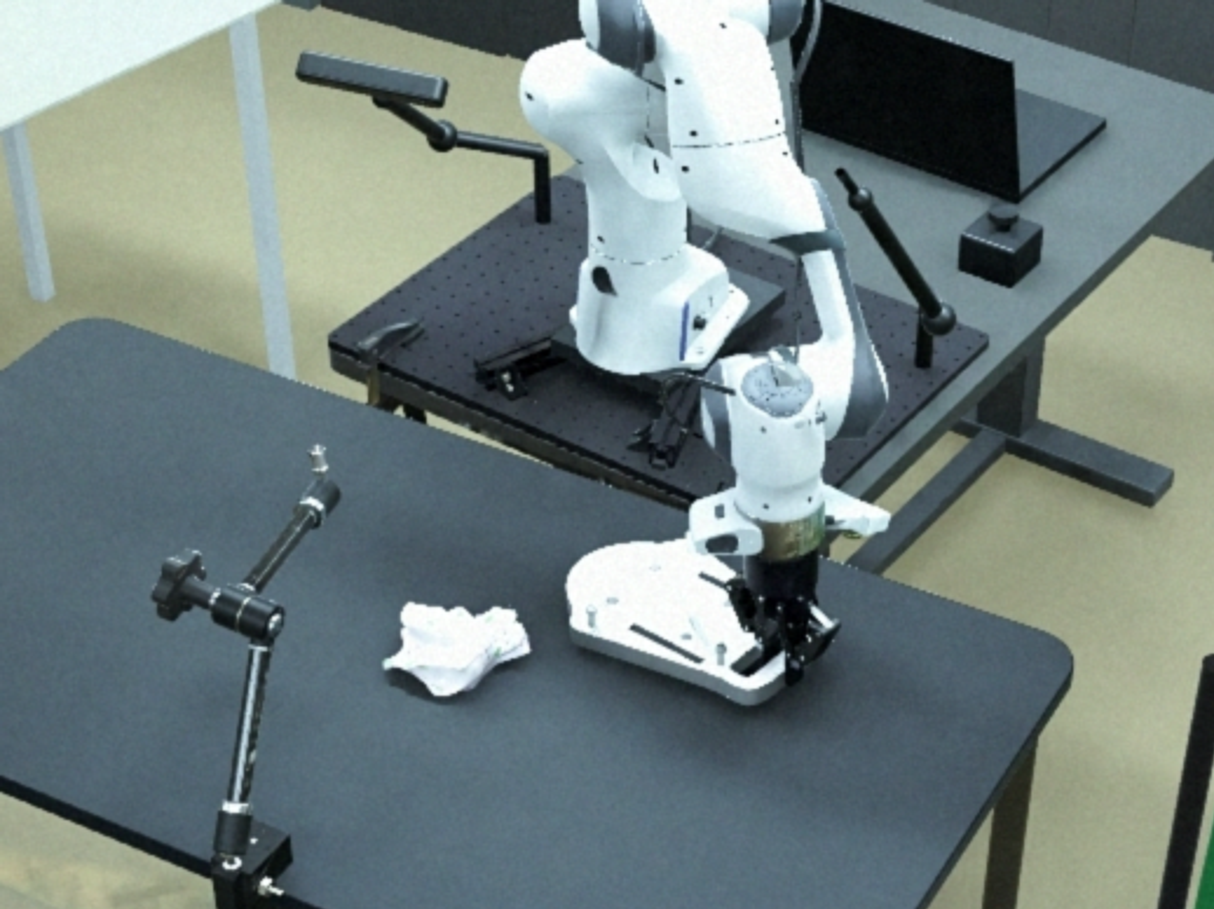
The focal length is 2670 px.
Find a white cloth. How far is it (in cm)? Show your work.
Location: (439, 652)
Endpoints: (403, 647), (522, 654)
Apparent size = √((522 - 403)² + (654 - 647)²) = 119 px
Real size ≈ 12.1 cm
Distance = focal length × real size / apparent size = 2670 × 12.1 / 119 = 271.5 cm
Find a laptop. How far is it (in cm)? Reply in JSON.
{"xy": [905, 76], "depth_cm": 342.7}
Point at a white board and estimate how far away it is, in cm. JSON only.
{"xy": [650, 584], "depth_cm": 280.4}
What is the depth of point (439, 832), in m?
2.544
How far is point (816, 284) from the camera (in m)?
2.578
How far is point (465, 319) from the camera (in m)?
3.218
